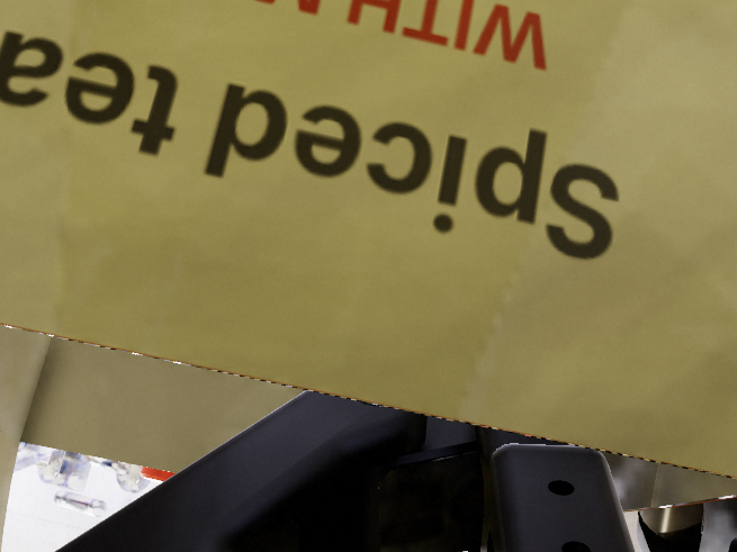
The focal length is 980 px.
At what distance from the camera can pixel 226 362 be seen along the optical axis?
0.082 m

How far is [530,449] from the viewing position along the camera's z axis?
0.325 ft

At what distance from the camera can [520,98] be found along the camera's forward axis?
92 millimetres

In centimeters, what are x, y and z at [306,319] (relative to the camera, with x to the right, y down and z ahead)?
(-0.5, 0.4, 8.4)

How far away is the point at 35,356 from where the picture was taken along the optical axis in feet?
0.652

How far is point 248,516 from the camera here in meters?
0.096

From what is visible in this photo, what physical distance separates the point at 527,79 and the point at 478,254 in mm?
19

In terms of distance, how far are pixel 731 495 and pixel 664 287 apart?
2.2cm

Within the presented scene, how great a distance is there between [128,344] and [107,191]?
0.014 metres

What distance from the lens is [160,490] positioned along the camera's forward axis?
0.099m

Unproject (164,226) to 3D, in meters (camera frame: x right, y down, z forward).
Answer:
(-0.017, -0.004, 0.084)

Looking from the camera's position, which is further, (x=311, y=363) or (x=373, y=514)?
(x=373, y=514)

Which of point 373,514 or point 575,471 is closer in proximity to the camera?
point 575,471

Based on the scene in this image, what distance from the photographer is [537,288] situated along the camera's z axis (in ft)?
0.285

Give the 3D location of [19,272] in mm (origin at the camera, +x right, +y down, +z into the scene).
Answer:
(-29, 0, 81)

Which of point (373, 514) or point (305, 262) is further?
point (373, 514)

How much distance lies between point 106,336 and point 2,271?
0.010 meters

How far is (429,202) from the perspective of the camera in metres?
0.088

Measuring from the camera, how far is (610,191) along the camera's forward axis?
90 millimetres
